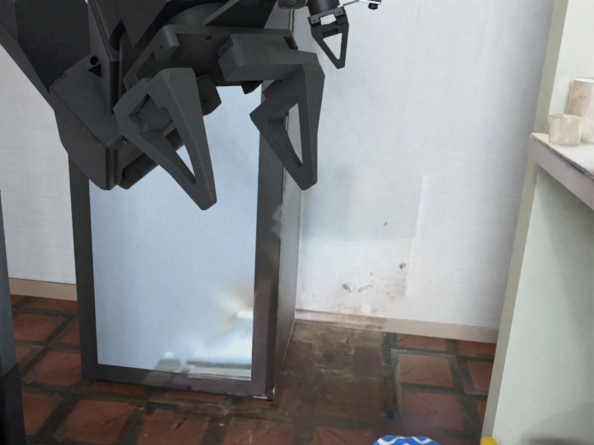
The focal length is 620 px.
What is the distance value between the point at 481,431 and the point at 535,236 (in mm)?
789

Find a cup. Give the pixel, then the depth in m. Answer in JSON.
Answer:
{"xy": [569, 129], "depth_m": 1.224}

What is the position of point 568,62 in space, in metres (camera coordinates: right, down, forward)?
(0.584, -0.343, 1.334)

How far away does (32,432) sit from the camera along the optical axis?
182.0 centimetres

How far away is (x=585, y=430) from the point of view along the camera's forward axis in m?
1.587

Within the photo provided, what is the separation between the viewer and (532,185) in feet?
4.748

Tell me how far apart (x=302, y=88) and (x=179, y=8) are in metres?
0.092

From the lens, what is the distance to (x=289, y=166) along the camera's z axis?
431 millimetres

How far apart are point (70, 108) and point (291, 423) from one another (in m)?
1.556

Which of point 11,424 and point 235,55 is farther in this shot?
point 11,424

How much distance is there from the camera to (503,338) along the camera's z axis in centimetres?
159.2

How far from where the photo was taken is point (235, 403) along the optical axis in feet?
6.602

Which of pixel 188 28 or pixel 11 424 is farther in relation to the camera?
pixel 11 424

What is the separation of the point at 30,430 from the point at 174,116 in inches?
69.85

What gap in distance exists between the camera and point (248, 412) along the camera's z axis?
1968mm

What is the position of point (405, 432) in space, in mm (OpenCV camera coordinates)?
(335, 648, 1915)

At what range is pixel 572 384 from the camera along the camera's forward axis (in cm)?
155.4

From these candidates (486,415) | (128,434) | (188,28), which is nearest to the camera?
(188,28)
